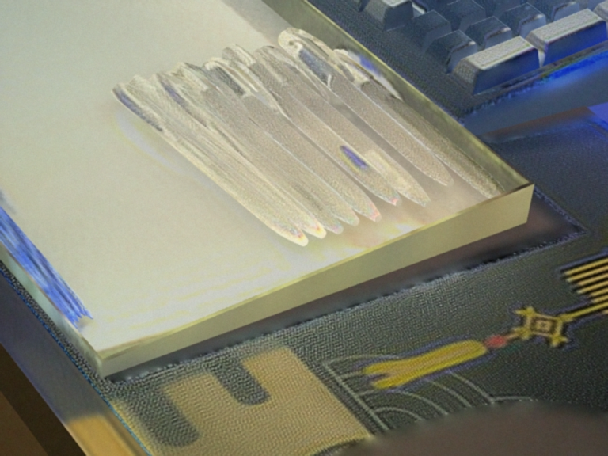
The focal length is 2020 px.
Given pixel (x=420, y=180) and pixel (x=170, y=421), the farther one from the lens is pixel (x=420, y=180).
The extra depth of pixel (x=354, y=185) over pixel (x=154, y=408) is 0.111 m.
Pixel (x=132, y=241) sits 0.778 m from the camera.
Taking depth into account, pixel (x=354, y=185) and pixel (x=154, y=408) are 0.154 m apart.
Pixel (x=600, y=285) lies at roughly 0.791 m from the camera.
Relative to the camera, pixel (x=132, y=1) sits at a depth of 0.936 m.
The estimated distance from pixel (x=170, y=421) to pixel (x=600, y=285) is 0.193 m.
